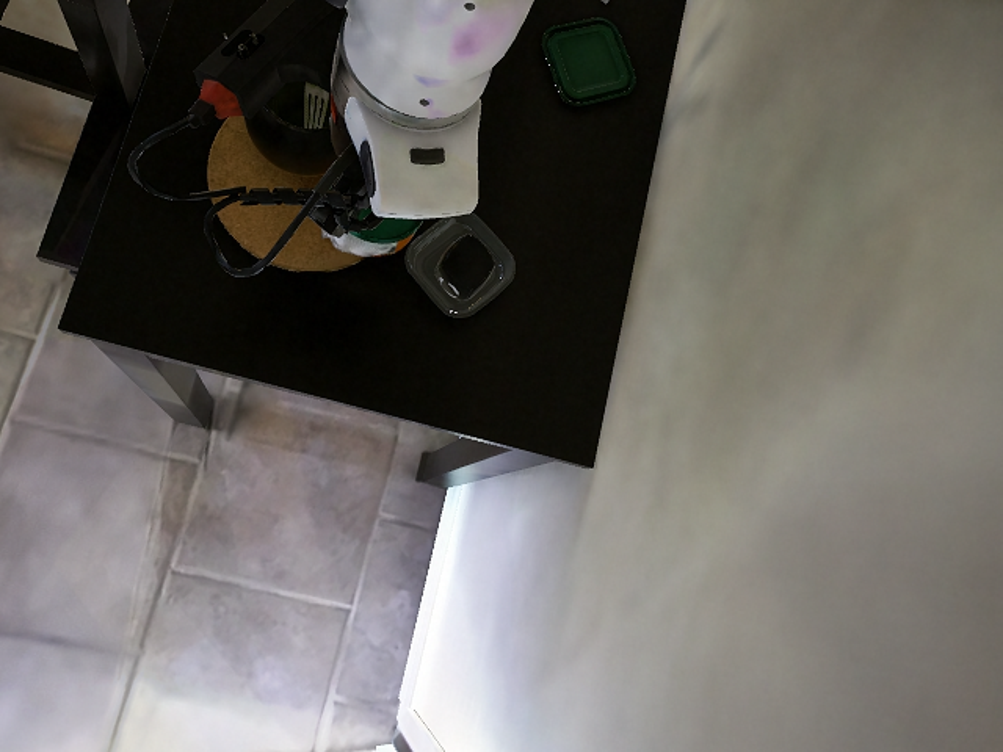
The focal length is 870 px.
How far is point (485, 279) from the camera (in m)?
0.806
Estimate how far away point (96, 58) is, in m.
1.271
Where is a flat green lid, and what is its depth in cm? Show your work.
Pixel: (591, 69)
Endpoints: (575, 21), (601, 99)
Size in pixels = sqrt((601 - 575)^2 + (99 - 21)^2) = 82 px
Physical size: about 8.8 cm
Depth = focal length * physical size / size in pixels = 870 * 8.8 / 82 = 93.4 cm
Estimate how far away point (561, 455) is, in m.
0.844
